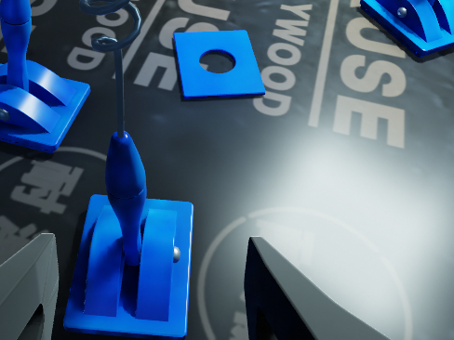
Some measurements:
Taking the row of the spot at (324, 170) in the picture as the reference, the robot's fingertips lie below it.
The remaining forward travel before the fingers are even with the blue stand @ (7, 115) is 8.2 cm.
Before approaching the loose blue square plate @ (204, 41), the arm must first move 2.0 cm right and 0.4 cm up.
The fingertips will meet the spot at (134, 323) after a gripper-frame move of 0.6 cm left, 3.7 cm down and 1.5 cm forward.
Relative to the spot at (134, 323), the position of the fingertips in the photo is higher.
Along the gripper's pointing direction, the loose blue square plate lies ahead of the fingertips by 13.8 cm.
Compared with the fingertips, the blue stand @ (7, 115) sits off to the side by 5.4 cm left.
